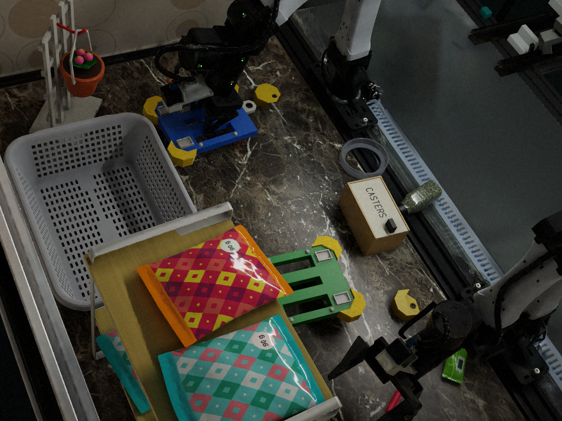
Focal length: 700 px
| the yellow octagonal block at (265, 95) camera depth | 150.8 centimetres. |
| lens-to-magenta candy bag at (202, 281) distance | 85.1 centimetres. |
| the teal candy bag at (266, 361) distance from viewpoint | 81.3 centimetres. |
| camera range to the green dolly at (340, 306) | 121.8 centimetres. |
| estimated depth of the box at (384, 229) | 131.8 centimetres. |
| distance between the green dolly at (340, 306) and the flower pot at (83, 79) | 60.5 centimetres. |
